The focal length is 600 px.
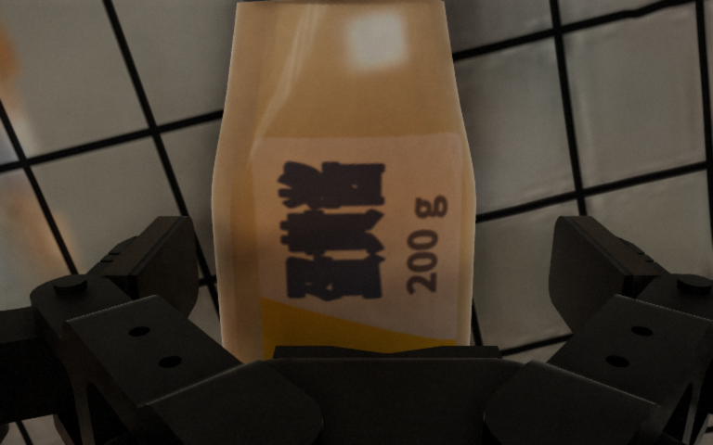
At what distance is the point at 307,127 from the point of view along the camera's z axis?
126 mm

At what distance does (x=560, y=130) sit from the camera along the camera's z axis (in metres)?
0.17

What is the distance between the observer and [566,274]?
0.13m

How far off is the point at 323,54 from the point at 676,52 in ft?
0.34

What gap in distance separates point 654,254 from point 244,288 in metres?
0.12

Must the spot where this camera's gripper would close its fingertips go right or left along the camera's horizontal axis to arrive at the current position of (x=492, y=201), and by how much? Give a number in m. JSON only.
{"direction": "right", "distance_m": 0.036}

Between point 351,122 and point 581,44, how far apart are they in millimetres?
77

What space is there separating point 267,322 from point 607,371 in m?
0.09

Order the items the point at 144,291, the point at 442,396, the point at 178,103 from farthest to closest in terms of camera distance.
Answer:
the point at 178,103
the point at 144,291
the point at 442,396

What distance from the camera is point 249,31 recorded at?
126mm

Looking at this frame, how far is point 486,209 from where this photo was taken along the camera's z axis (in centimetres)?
17.6

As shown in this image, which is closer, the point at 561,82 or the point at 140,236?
the point at 140,236

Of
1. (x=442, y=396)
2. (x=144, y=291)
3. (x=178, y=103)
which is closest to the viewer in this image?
(x=442, y=396)

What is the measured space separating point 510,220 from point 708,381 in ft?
0.28

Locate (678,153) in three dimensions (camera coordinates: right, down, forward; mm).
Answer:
(93, -20, 172)

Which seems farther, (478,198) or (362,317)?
(478,198)

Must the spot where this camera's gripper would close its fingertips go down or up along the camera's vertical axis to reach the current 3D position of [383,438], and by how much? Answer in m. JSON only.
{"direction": "down", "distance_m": 0.017}

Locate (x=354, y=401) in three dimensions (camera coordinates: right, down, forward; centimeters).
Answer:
(0.0, 2.1, 6.9)

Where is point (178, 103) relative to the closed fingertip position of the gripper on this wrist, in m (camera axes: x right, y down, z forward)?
(-0.053, -0.039, 0.016)

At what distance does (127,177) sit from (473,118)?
10.0 centimetres

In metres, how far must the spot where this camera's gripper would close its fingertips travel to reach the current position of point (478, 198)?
0.04

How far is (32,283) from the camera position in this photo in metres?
0.18

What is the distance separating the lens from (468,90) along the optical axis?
166 mm

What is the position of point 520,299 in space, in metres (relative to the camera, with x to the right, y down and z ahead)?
(0.051, 0.024, 0.186)

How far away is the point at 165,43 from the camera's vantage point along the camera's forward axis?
0.16 m

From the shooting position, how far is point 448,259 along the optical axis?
0.463ft
